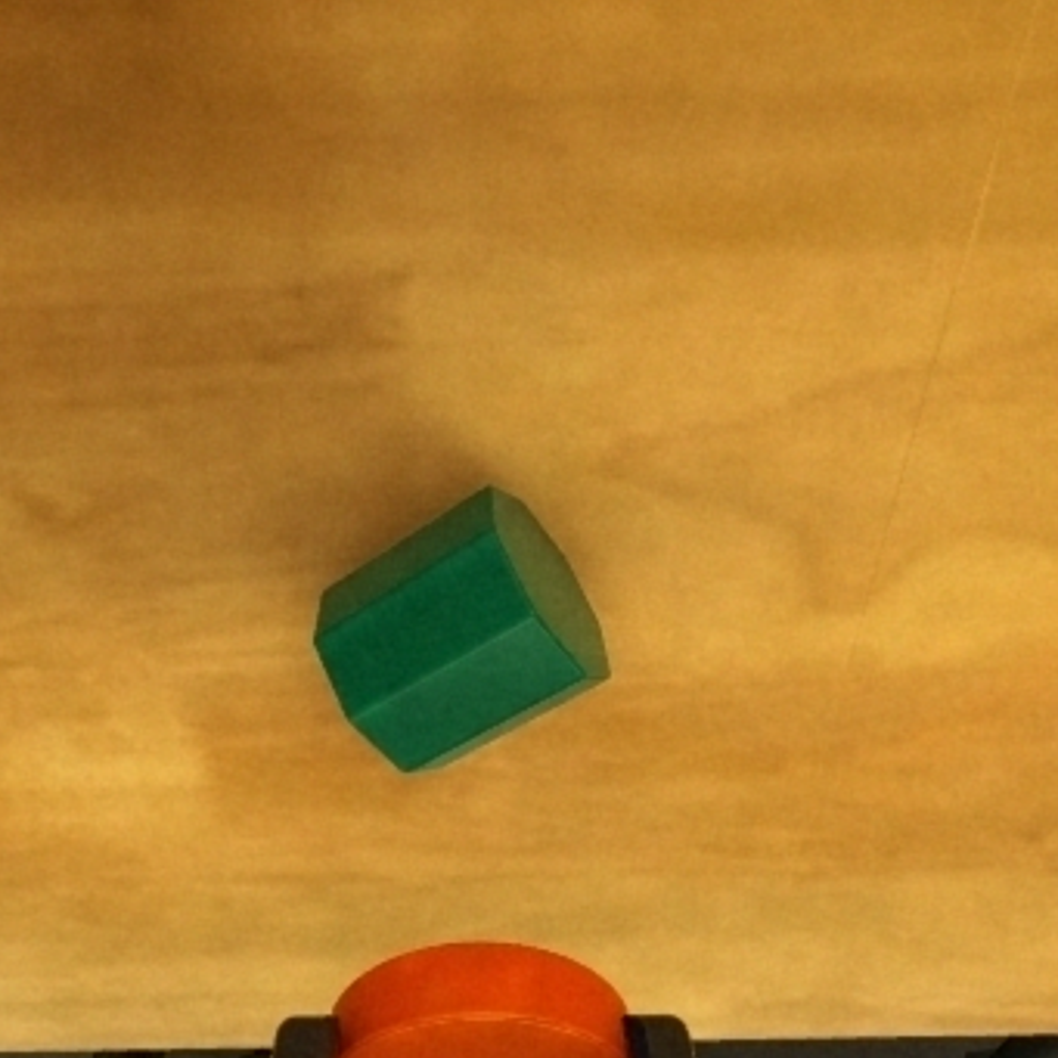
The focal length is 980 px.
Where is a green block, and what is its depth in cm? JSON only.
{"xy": [522, 625], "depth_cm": 15.2}
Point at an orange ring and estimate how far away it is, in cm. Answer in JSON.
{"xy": [429, 1028], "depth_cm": 10.3}
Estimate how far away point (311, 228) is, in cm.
15.2
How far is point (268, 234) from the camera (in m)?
0.15
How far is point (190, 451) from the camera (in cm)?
17.5
